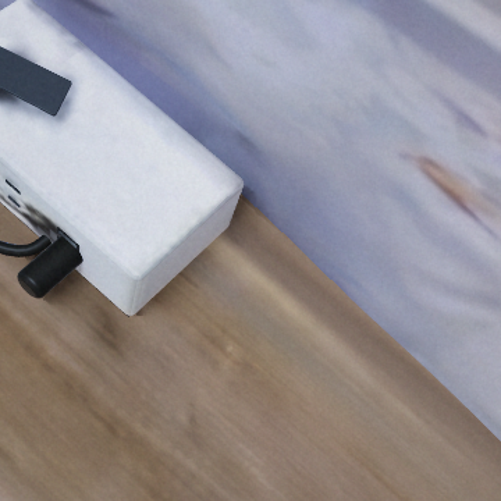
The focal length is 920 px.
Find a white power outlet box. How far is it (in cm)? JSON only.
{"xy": [160, 199], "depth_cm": 39.8}
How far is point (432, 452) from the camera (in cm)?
42.7
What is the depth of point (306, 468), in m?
0.410
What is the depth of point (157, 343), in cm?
42.0
